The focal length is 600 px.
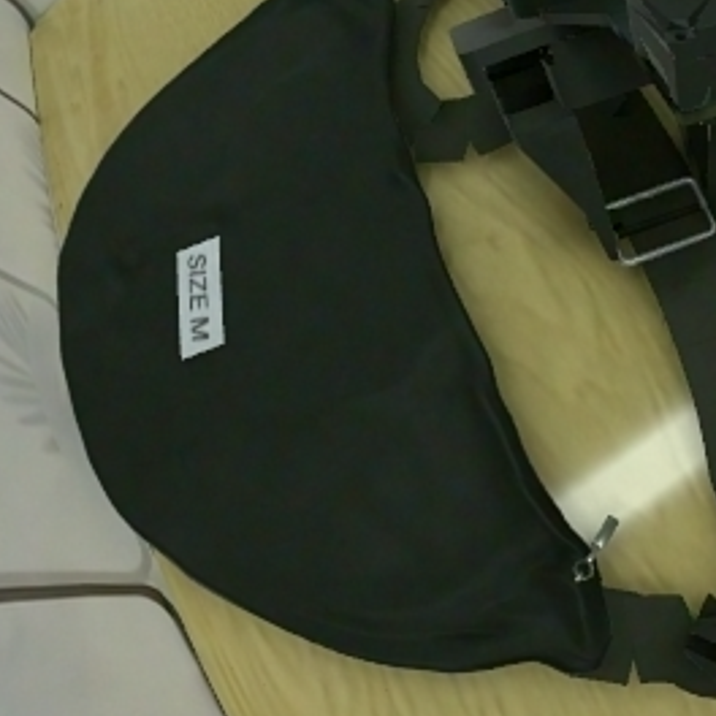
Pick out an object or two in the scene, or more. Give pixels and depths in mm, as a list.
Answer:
- black cross body bag (196, 353): 292 mm

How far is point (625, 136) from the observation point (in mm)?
228

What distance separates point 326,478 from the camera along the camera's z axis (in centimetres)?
25.5

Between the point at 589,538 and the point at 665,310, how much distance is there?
93mm

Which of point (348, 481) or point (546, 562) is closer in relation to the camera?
point (546, 562)

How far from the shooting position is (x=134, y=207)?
12.87 inches

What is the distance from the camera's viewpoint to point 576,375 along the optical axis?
9.03 inches

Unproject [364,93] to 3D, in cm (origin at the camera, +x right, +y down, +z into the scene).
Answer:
(0.2, -13.3, 28.3)

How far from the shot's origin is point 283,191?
289mm

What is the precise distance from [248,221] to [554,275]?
5.98 inches

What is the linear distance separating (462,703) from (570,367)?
148 mm

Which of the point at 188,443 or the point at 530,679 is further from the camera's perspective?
the point at 188,443

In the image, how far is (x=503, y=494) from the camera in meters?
0.22

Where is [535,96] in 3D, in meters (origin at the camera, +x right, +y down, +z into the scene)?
(0.057, -0.086, 0.178)

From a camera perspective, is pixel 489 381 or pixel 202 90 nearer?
pixel 489 381

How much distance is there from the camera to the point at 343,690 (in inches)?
9.57

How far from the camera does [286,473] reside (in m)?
0.26

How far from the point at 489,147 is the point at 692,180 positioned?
0.306 feet
